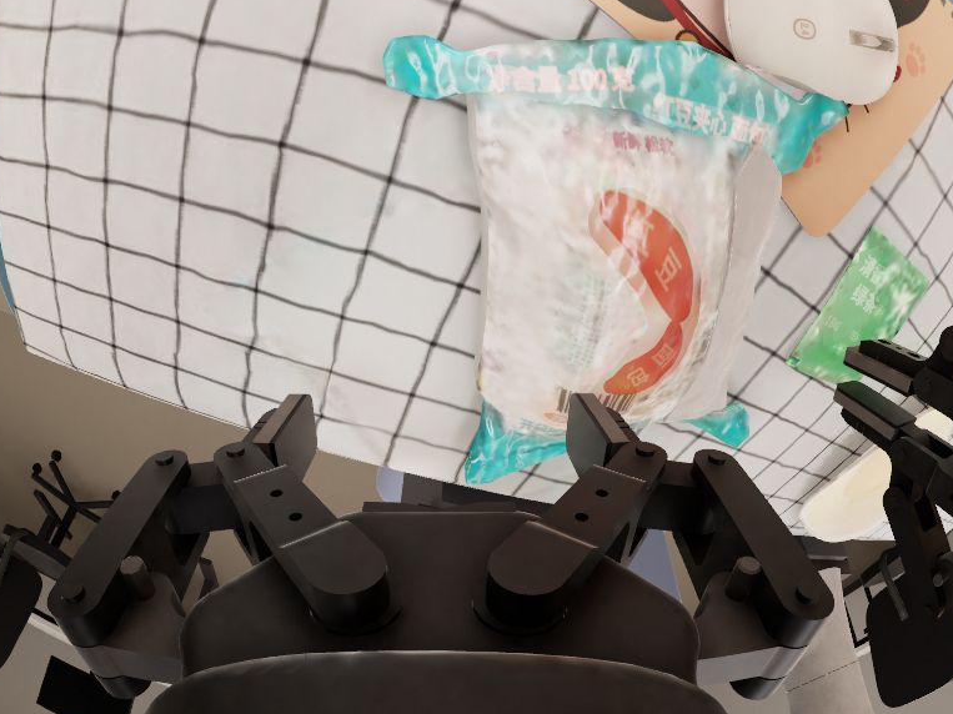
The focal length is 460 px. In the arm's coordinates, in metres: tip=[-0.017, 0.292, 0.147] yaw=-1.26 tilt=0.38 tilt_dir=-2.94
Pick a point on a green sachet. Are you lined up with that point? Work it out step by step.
Green sachet: at (884, 286)
Going straight down, the gripper lands at: (448, 293)
Offset right in the image ≈ 0.259 m
Offset up in the image ≈ 0.031 m
Image right, in the arm's axes = (cos(yaw), sin(yaw)) = (cos(-1.26), sin(-1.26)) = (0.306, -0.952)
Image up, in the arm's axes = (-sin(yaw), cos(yaw)) = (0.952, 0.306)
Move = offset right × image right + offset up × image up = 0.259 × (0.306, -0.952) + 0.031 × (0.952, 0.306) = (0.109, -0.237) m
Goal = tip + move = (-0.017, 0.292) + (0.109, -0.237) = (0.092, 0.055) m
Distance to move = √(0.109² + (-0.237)²) = 0.261 m
Lined up (within 0.02 m)? 0.261 ≥ 0.02, so no
